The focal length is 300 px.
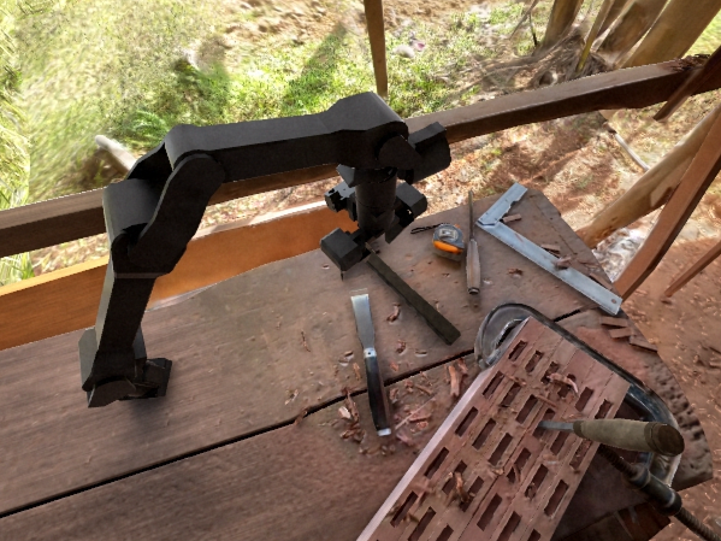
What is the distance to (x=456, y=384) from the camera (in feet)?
1.626

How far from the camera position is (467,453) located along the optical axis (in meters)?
0.390

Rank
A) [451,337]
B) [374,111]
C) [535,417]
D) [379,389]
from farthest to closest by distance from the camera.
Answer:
[451,337]
[379,389]
[535,417]
[374,111]

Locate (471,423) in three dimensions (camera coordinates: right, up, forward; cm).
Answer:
(15.3, -20.9, 40.6)

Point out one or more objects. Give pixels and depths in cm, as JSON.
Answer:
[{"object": "black handled wide chisel", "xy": [368, 334], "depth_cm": 54.1}, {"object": "wood handled chisel", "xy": [657, 435], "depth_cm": 24.2}, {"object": "tape measure", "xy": [442, 239], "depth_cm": 59.9}, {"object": "silver steel try square", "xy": [535, 254], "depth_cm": 60.2}, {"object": "brown handled file", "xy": [472, 245], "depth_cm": 60.9}]

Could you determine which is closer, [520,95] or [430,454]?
[430,454]

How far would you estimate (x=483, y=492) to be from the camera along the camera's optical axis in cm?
36.9

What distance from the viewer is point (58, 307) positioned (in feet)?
3.586

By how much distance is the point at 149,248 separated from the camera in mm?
268

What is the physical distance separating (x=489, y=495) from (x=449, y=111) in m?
0.709

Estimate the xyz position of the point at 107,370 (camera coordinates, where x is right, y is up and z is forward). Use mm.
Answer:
(-322, -127, 392)

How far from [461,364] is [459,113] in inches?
21.09

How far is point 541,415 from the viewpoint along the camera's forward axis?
1.332 feet

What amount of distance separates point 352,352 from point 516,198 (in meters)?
0.494

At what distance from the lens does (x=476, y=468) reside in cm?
38.2

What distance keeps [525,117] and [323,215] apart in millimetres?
740

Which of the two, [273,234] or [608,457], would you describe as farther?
[273,234]

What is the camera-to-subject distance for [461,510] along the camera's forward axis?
1.188ft
